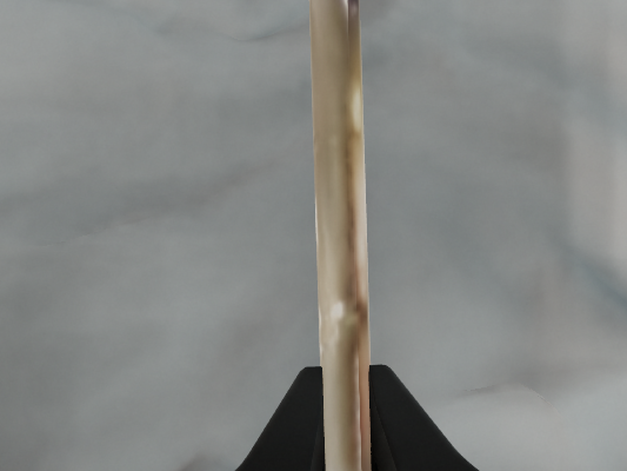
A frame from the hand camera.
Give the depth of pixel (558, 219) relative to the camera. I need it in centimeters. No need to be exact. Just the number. 21
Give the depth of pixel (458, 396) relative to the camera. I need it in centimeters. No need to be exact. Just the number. 19
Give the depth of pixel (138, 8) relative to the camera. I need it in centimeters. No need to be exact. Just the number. 22
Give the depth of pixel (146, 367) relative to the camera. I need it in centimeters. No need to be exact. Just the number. 20
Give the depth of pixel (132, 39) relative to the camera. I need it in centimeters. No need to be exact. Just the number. 22
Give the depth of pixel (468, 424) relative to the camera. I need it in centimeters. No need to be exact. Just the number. 19
